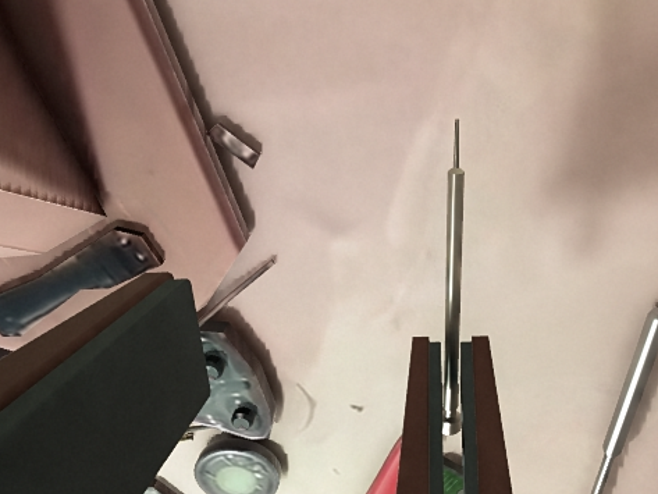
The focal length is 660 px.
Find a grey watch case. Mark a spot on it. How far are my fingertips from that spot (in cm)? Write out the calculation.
Where the fingertips would meet: at (454, 300), depth ~ 11.2 cm
Grey watch case: at (252, 471), depth ~ 25.3 cm
Ahead = object depth - fingertip depth = 25.3 - 11.2 = 14.1 cm
Right of the fingertips ~ -7.1 cm
Down from the fingertips ~ 5.7 cm
Straight-line distance = sqrt(ahead**2 + right**2 + down**2) = sqrt(14.1**2 + (-7.1)**2 + 5.7**2) = 16.8 cm
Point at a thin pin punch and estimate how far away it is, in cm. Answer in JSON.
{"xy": [448, 420], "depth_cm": 18.9}
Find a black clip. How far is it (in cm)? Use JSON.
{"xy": [13, 309], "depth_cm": 21.2}
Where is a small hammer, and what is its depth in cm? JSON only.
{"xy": [635, 384], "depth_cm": 22.6}
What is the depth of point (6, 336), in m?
0.218
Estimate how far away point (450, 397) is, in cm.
18.5
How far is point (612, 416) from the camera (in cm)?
23.9
